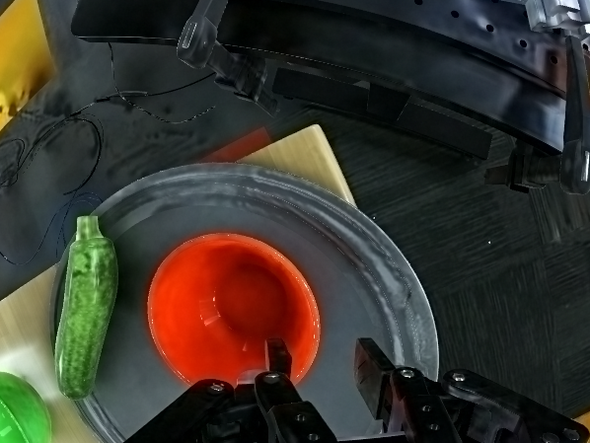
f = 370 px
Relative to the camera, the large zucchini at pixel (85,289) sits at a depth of 241 millimetres.
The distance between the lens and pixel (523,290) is 921 millimetres.
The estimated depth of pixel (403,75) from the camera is 229 millimetres.
